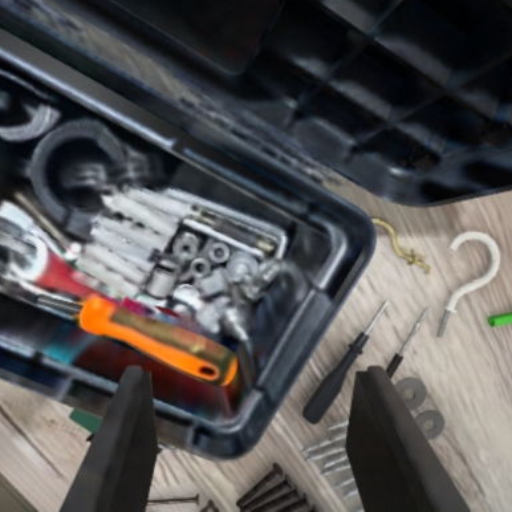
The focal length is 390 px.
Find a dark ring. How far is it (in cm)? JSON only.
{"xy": [43, 218], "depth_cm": 17.3}
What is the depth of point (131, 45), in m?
0.119
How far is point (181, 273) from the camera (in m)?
0.189
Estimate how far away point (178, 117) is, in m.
0.127
